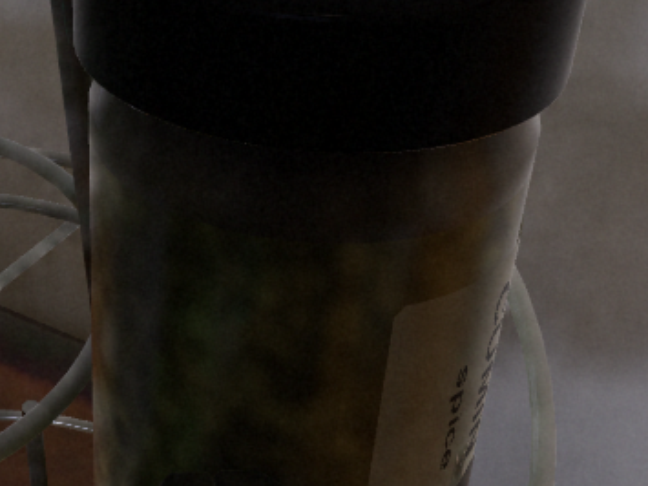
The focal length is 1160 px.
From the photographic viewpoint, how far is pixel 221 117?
3.55 inches

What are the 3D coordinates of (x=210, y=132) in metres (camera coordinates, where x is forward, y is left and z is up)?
(0.091, 0.009, 0.009)

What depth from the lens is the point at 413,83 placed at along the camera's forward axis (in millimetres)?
89

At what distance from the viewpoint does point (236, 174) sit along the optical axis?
3.74 inches

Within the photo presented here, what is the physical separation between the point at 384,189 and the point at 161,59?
0.021 metres

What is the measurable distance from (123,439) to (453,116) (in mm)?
50

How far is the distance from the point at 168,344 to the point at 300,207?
2.1 centimetres

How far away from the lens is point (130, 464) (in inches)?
4.66

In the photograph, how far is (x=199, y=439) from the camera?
11.0cm

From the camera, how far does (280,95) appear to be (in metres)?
0.088

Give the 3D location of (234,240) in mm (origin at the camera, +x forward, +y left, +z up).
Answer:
(97, 7, 0)

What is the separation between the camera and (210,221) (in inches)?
3.82

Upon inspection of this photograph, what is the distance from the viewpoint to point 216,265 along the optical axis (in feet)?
0.325

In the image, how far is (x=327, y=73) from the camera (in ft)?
0.285

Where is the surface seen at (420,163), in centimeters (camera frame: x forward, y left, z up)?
(9.7, -0.8, 0.6)

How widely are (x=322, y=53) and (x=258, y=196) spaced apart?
0.014 m
